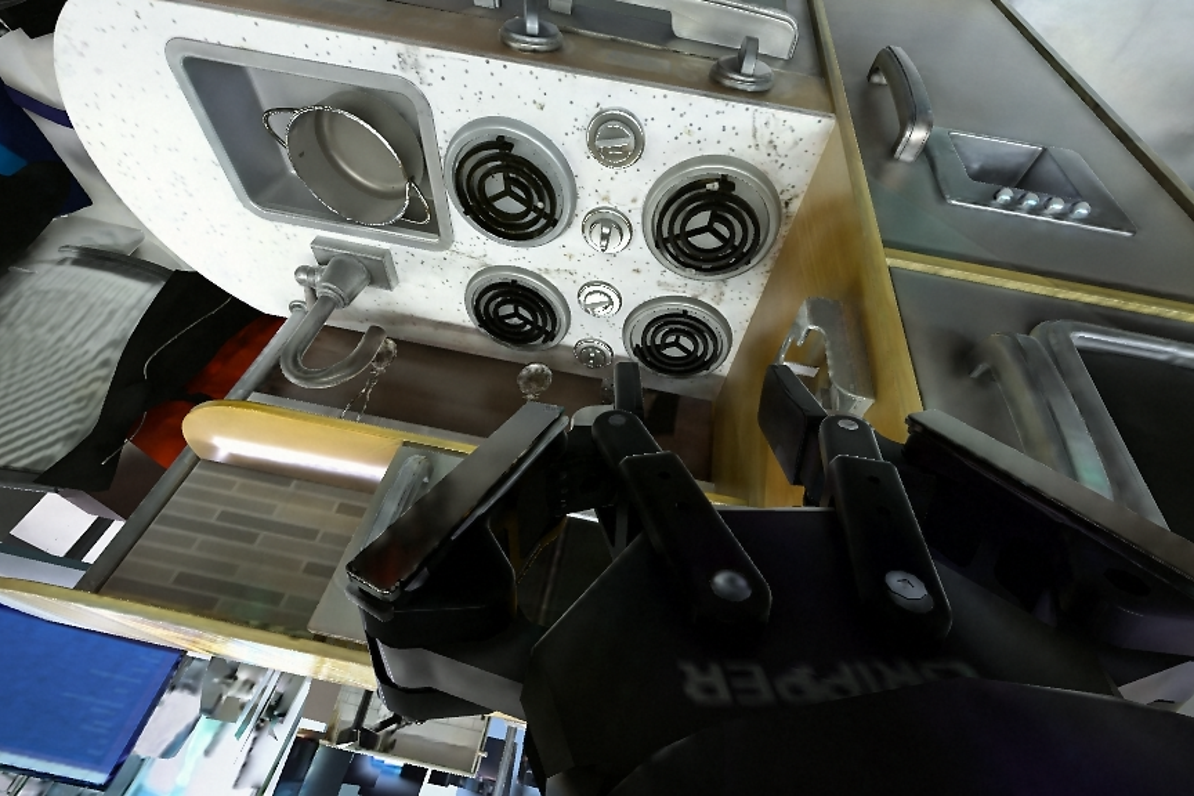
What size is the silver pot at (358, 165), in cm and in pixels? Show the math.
Real size ≈ 13.5 cm
Edges: (300, 178), (419, 148)
Size in the image = √((419 − 300)² + (178 − 148)²) = 123 px
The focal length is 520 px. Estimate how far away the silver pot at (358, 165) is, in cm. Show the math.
Depth = focal length × real size / size in the image = 520 × 13.5 / 123 = 57.1 cm
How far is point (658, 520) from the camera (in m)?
0.087
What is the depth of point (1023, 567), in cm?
10.3
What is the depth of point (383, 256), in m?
0.609
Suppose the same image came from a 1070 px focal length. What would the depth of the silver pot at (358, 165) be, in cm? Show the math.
Depth = focal length × real size / size in the image = 1070 × 13.5 / 123 = 117.4 cm
